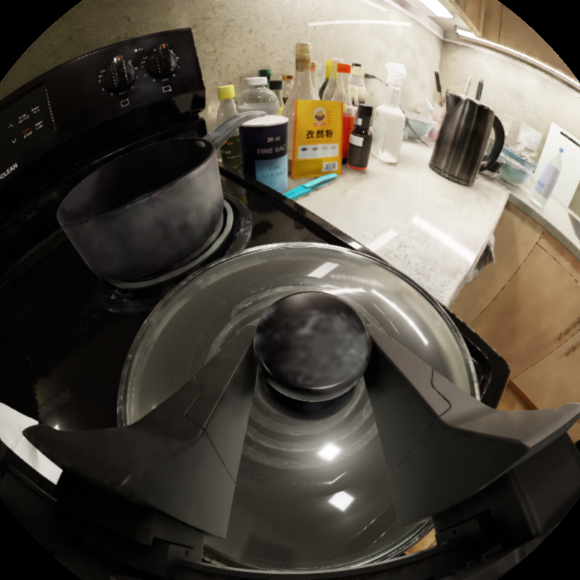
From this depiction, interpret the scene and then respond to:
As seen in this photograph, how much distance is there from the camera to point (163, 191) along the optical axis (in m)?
0.169

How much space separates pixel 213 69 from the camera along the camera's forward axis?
0.380 m

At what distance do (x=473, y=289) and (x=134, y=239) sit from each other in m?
1.207

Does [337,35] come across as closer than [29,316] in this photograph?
No

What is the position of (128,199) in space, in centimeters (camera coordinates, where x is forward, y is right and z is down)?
(30.1, -24.5, -13.7)

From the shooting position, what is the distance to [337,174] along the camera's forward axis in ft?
1.592

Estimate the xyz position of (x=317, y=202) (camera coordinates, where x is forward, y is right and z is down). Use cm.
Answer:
(41.2, 4.8, -15.5)

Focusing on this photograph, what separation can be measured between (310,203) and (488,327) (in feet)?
3.572

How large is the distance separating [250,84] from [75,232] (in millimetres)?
387

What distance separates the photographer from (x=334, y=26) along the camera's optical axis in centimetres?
42.3

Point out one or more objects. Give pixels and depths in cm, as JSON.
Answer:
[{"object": "small dark sauce bottle", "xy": [362, 131], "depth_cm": 43.5}, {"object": "water bottle", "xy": [542, 195], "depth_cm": 49.0}, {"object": "spray bottle", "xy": [384, 145], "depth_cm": 52.1}, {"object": "yellow spice bag", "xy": [325, 139], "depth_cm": 42.2}, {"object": "electric kettle", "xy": [476, 124], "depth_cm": 38.1}, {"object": "dark grey saucepan", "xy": [140, 236], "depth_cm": 18.0}]

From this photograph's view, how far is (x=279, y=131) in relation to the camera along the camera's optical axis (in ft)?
1.100

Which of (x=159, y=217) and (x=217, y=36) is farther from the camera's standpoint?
(x=217, y=36)

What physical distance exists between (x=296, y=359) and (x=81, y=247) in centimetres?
23.2

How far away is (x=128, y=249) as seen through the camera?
0.598 feet

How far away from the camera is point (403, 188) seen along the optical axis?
463 millimetres

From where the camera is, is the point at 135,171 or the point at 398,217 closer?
the point at 135,171

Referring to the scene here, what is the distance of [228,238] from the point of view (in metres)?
0.311
